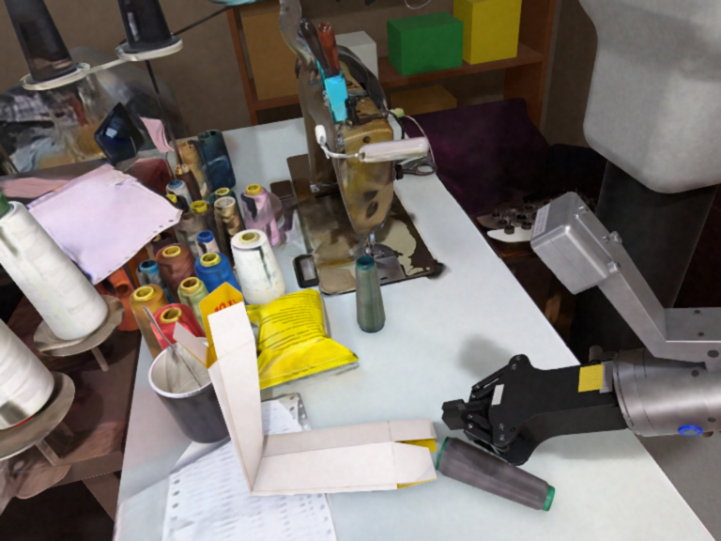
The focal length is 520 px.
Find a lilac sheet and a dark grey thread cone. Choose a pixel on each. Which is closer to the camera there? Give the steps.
Lilac sheet: pixel (92, 221), depth ≈ 71.4 cm
Dark grey thread cone: pixel (454, 451), depth ≈ 50.3 cm
Comparison: 50.3 < 71.4
Closer to the camera: dark grey thread cone
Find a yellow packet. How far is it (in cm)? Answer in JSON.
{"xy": [289, 346], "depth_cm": 62.0}
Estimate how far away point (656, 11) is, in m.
0.49
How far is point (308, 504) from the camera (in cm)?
51.2
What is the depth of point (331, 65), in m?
0.64
